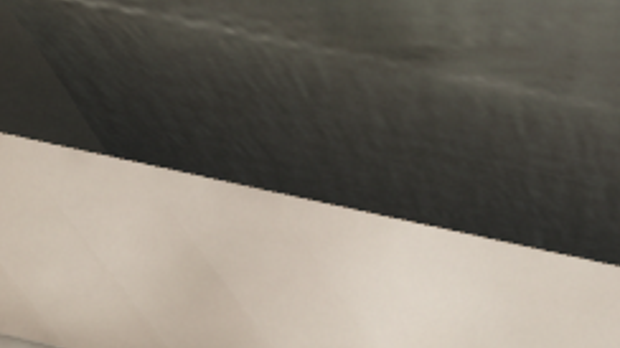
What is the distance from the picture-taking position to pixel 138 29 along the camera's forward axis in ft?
1.16

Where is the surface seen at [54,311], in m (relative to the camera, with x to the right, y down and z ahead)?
(-0.042, 0.023, 0.252)

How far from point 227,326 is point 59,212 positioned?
0.118ft

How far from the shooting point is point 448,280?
0.25 m

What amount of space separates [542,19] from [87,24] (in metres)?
0.12

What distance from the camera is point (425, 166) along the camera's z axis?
386mm

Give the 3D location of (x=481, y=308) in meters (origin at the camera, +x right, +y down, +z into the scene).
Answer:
(0.028, 0.022, 0.244)

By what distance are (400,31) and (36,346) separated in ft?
0.38

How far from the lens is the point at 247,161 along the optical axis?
0.42m

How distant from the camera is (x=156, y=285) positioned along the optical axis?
0.25m

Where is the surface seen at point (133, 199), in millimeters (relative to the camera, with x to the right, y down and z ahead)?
(-30, 4, 259)

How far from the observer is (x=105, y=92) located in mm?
400

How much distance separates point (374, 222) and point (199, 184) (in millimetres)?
31

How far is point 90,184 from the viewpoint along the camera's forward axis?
261 millimetres

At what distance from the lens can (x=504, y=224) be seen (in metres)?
0.41

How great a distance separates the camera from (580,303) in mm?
242
